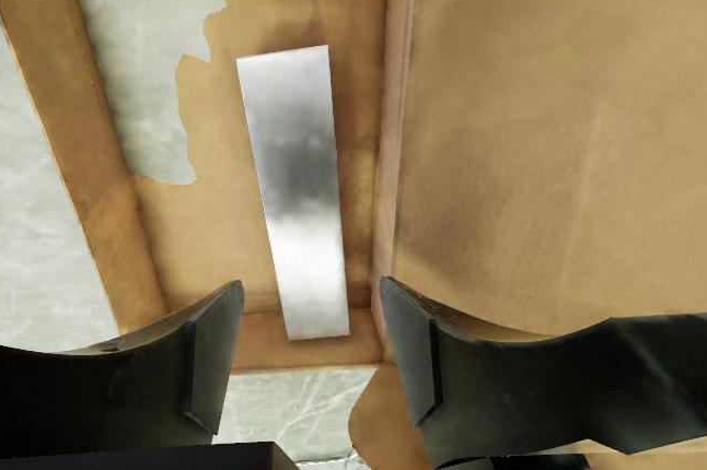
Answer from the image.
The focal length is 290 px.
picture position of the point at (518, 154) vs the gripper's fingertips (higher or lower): Higher.
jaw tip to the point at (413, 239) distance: 2.4 inches.
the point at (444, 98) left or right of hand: Right.
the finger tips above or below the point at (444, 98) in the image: Below.
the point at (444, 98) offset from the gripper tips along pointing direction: 1.7 inches.
